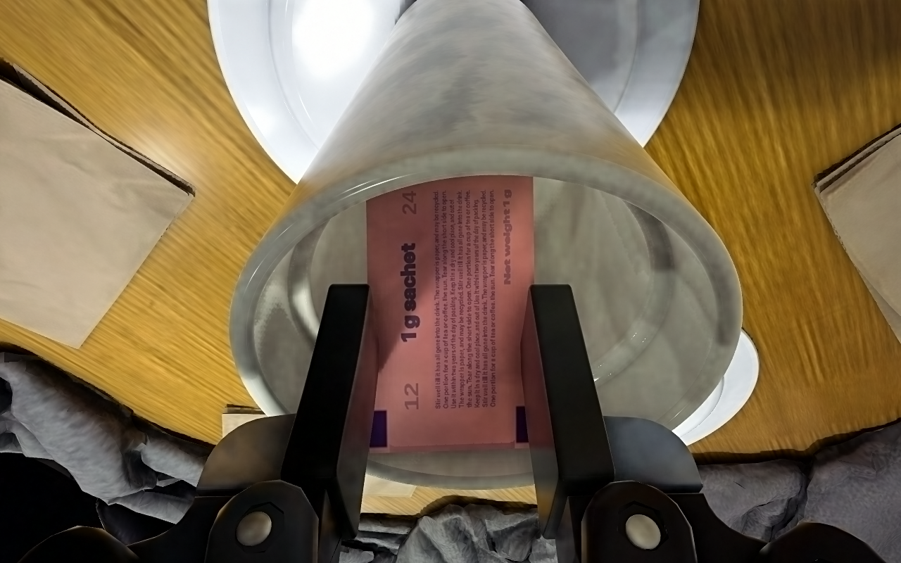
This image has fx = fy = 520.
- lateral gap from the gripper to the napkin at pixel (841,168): 17.9 centimeters to the right
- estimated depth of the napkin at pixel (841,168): 23.8 centimeters
